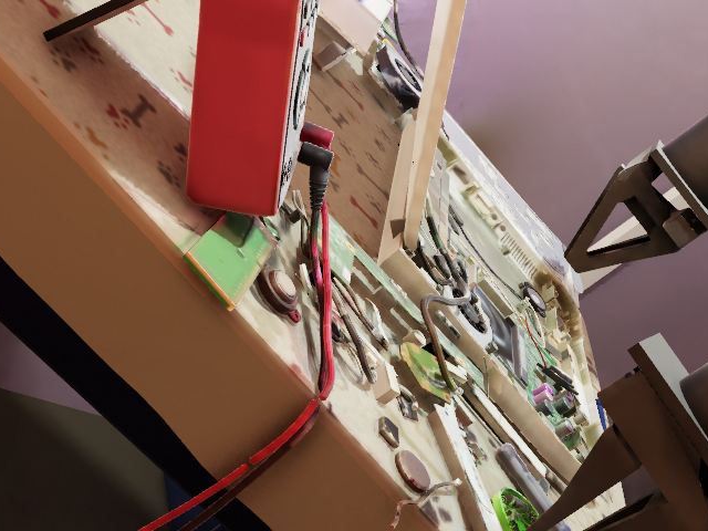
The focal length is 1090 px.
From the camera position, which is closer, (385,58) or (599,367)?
(385,58)

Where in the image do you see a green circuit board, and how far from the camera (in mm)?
(240,241), 459 mm

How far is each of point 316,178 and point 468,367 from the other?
5.60 inches

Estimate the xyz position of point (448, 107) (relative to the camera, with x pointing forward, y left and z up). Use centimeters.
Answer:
(131.3, -11.4, 19.0)

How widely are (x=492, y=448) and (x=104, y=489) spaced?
3.369ft

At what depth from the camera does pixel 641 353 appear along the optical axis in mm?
449

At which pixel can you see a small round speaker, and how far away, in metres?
(273, 284), 0.454 metres

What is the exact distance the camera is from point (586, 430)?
680 mm

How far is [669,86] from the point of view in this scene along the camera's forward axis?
1.429 metres

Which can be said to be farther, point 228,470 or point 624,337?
point 624,337

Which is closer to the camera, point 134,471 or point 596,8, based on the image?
point 596,8

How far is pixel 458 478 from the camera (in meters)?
0.483

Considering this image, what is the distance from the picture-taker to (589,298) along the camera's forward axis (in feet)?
5.880

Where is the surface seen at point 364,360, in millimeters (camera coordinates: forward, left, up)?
(470, -5, -41)

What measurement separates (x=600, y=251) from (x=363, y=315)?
0.326m

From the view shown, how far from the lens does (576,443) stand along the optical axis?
626 millimetres

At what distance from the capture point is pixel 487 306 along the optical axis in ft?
2.176

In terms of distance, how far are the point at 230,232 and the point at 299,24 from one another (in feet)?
0.305

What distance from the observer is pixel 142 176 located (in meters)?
0.435
